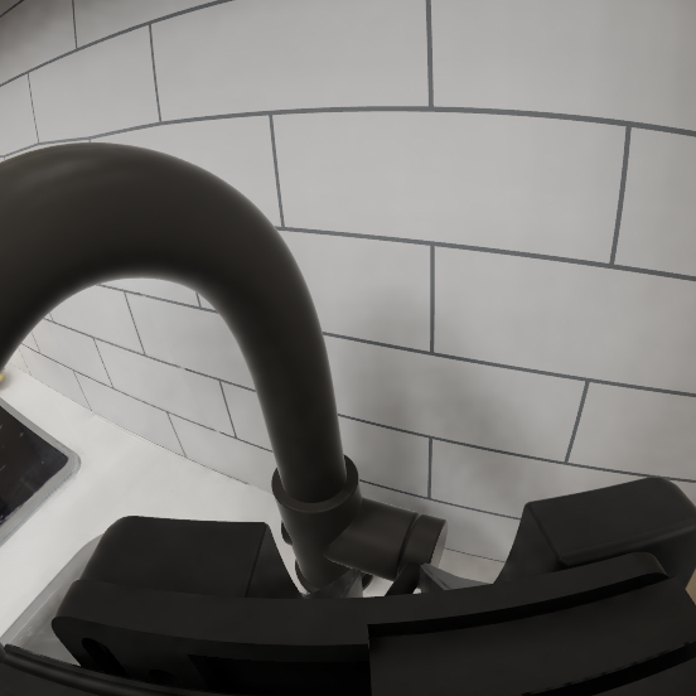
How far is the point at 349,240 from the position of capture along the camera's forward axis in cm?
13.9

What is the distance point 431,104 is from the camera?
106mm

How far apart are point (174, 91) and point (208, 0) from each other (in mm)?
34

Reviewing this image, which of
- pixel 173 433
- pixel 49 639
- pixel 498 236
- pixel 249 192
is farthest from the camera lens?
pixel 173 433

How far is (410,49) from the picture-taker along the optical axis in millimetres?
100

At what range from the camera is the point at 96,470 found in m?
0.261

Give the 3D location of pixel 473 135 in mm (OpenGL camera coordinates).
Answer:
(31, 52, -106)

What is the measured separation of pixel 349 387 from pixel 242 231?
9.4 centimetres

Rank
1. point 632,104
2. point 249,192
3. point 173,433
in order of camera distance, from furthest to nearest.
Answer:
point 173,433 → point 249,192 → point 632,104

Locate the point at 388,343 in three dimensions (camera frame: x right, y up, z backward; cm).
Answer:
(1.3, 0.1, -15.4)

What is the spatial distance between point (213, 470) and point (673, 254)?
24.6 centimetres

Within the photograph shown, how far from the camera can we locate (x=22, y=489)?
0.240 m

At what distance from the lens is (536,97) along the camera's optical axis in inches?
3.69

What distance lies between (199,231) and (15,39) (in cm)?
20.8

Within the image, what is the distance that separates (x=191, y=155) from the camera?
14.8 centimetres

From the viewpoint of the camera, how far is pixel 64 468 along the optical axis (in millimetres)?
256

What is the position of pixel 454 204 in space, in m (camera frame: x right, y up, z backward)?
(0.028, 0.038, -0.119)

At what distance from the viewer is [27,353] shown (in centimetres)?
32.8

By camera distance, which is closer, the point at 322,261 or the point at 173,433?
the point at 322,261

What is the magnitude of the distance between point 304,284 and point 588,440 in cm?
10.4

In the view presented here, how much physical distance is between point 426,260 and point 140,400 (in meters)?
0.200

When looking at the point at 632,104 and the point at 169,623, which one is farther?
the point at 632,104

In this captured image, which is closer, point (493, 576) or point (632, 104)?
point (632, 104)
